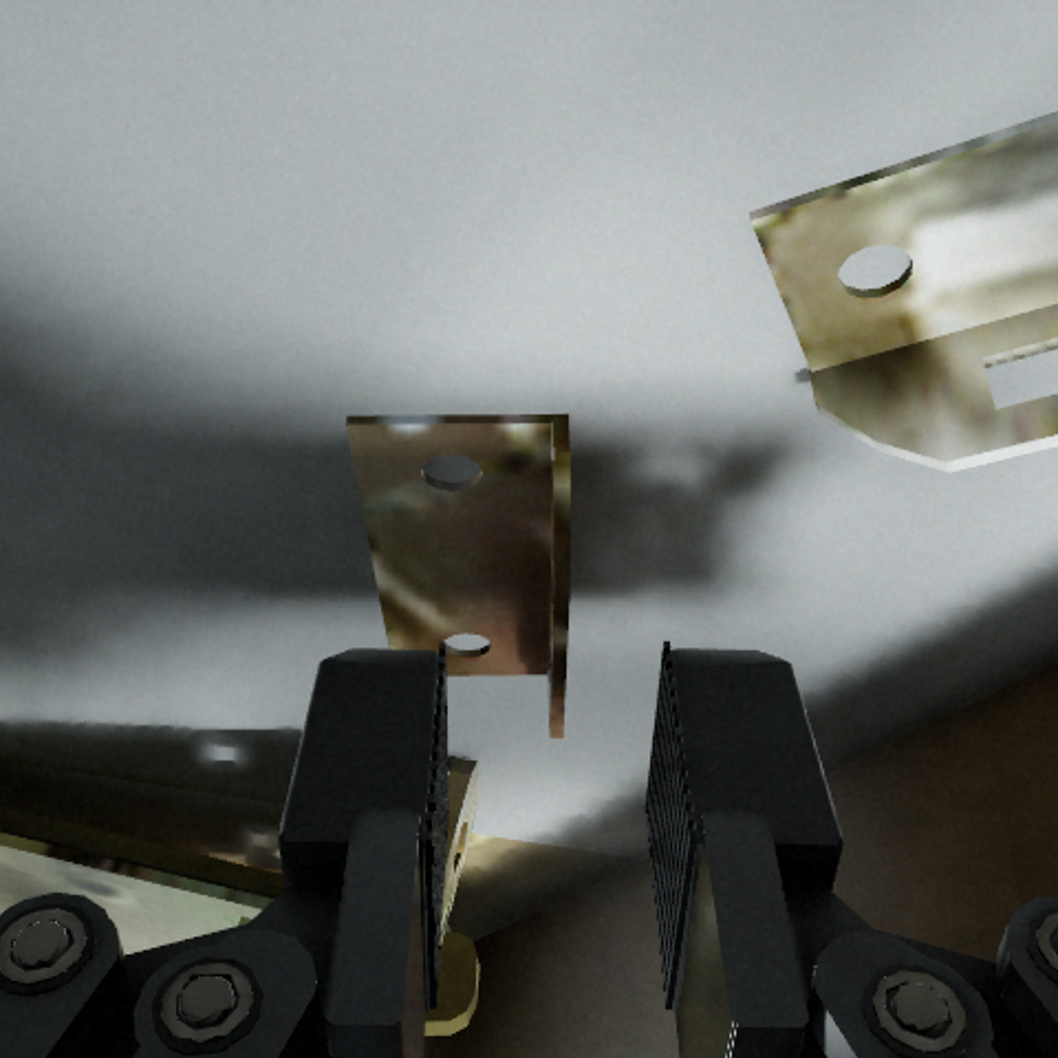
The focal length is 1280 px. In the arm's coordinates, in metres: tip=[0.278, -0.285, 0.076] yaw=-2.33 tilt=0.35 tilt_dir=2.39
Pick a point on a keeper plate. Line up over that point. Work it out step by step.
Keeper plate: at (492, 574)
Spot straight below the gripper: (547, 519)
Offset right in the image ≈ -0.005 m
Offset up in the image ≈ -0.009 m
Image right, in the arm's axes = (cos(yaw), sin(yaw)) = (cos(-2.33), sin(-2.33)) = (-0.688, -0.725)
Image up, in the arm's axes = (-sin(yaw), cos(yaw)) = (0.725, -0.688)
Move = offset right × image right + offset up × image up = -0.005 × (-0.688, -0.725) + (-0.009) × (0.725, -0.688) = (-0.003, 0.010) m
Goal = tip + move = (0.278, -0.285) + (-0.003, 0.010) = (0.275, -0.275) m
Length of the move = √((-0.003)² + 0.010²) = 0.010 m
Lined up before the move (within 0.02 m)? 0.010 < 0.02, so yes
